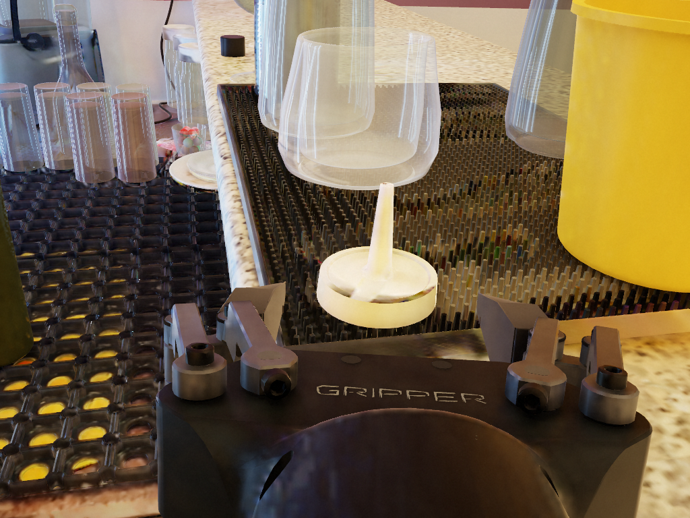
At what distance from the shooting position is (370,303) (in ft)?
0.820

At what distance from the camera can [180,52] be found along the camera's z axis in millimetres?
1286

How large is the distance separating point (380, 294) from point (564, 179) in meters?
0.124

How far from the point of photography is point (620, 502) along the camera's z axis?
0.113 m

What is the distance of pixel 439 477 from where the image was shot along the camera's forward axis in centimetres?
7.5

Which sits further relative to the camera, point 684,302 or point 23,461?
point 23,461

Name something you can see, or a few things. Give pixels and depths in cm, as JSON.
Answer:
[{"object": "upturned glass", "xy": [83, 114], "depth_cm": 102.4}, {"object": "low tumbler", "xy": [370, 127], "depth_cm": 35.7}]

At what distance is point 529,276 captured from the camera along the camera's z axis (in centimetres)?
30.8

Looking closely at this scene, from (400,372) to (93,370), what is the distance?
58.9 centimetres

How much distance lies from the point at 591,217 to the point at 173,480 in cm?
23.9

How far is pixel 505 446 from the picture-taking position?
0.291ft

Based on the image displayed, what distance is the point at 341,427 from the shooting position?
0.297 ft

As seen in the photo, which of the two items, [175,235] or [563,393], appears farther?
[175,235]

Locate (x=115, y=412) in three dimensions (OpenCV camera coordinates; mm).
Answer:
(-215, 144, 596)

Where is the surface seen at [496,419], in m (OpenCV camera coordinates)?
(0.028, 0.029, 0.116)

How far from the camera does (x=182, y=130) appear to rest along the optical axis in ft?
4.011

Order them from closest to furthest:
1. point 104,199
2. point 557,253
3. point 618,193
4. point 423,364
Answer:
1. point 423,364
2. point 618,193
3. point 557,253
4. point 104,199

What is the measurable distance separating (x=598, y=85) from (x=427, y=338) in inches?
5.18
